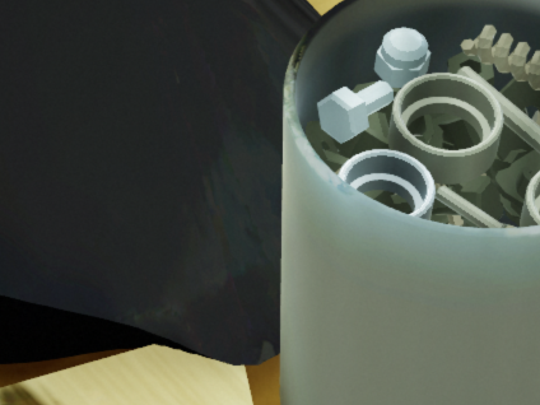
**Question:** Give the 3D distance separating the thin metal pin seen at column 454, row 201 and the spot at column 330, row 200. [meters]
**Answer:** ~0.040 meters

**Question:** How far into the scene is the beige-grey metal bush seen at column 406, row 102, counting from the camera (meters)?
**Answer:** ~0.797 meters

**Question:** Is the silvery metal bush seen at column 371, row 171 nearer the camera than the spot at column 238, row 13 is?
**Answer:** yes

**Question:** Report the point-to-point distance between the spot at column 538, row 251 and the beige-grey metal bush seen at column 406, row 102. [meters]
**Answer:** ~0.071 meters

**Question:** Give me the direct distance from the spot at column 455, row 325 to the spot at column 442, row 68. [meters]
**Answer:** ~0.101 meters

